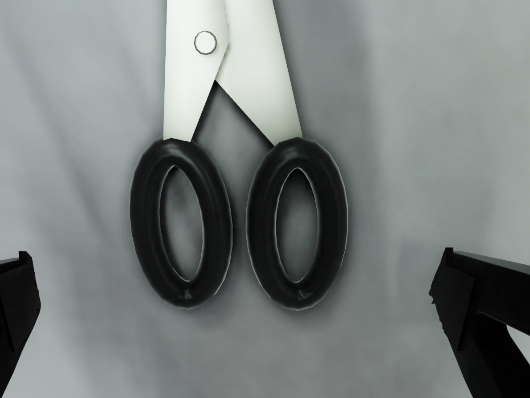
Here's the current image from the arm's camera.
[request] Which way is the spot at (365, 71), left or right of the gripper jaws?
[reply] right
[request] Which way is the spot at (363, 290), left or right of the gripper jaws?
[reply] right
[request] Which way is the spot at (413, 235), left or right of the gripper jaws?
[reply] right
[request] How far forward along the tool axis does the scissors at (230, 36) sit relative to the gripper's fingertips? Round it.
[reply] 3 centimetres
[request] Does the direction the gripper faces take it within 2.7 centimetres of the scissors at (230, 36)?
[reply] no
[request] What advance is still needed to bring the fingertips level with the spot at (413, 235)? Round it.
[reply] 4 centimetres
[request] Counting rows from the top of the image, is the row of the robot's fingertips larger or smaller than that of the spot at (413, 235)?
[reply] larger
